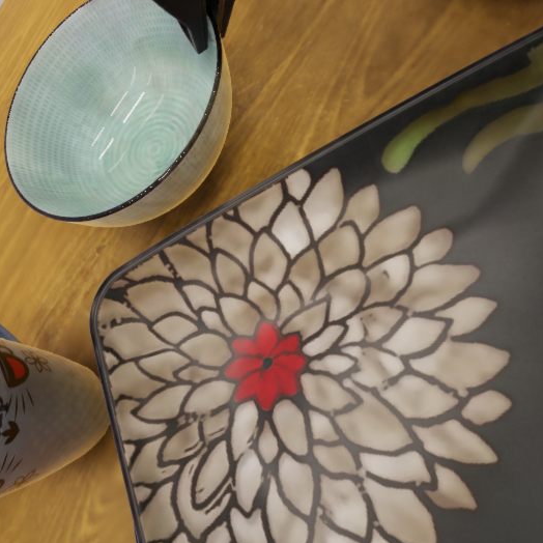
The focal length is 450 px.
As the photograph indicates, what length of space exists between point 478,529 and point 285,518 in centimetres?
5.4

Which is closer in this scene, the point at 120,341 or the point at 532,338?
the point at 532,338

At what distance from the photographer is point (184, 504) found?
141mm

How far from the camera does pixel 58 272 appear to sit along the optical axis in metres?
0.26

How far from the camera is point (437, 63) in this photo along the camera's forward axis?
215 mm

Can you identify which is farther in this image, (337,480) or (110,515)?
(110,515)

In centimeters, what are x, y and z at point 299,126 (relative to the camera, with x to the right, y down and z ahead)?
(1.3, -7.2, 23.0)

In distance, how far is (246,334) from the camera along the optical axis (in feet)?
0.52

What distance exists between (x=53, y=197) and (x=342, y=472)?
0.17 m

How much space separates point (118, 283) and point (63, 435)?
0.08 m

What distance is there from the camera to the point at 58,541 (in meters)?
0.22

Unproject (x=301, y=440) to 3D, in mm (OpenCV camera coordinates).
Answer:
(9, 55, 145)

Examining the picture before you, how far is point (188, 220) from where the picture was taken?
0.24 m

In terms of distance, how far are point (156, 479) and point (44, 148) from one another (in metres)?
0.17

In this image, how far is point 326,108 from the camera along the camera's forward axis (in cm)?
22.8

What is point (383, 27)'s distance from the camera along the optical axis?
8.99 inches

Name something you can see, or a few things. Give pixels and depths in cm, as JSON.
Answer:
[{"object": "light green bowl", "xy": [105, 160], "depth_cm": 23.4}]

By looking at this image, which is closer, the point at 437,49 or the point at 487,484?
the point at 487,484
